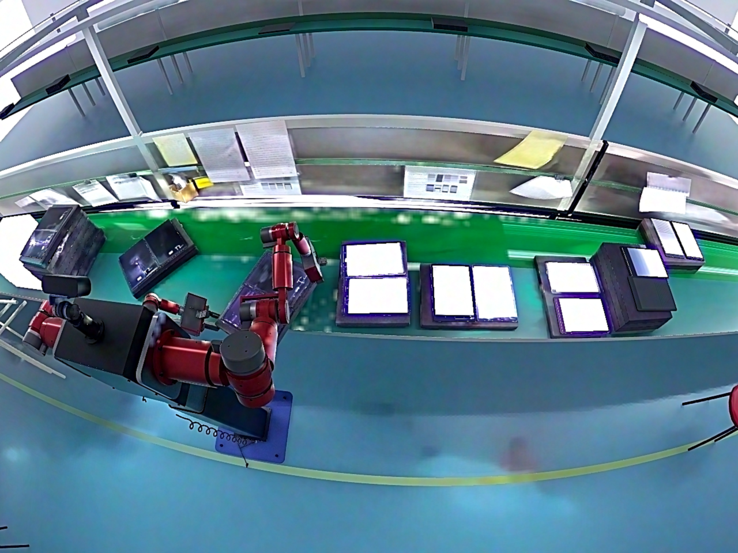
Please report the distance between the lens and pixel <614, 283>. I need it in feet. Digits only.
4.0
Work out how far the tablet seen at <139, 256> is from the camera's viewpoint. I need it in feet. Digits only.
4.8
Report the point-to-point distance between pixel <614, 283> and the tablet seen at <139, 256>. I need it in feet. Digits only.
7.1
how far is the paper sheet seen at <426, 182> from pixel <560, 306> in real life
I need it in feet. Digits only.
2.5
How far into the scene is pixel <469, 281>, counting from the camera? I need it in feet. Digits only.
4.5
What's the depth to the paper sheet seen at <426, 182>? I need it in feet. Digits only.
4.9
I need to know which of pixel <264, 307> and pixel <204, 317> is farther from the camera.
pixel <204, 317>
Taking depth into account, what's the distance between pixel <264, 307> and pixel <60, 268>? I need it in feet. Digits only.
4.1
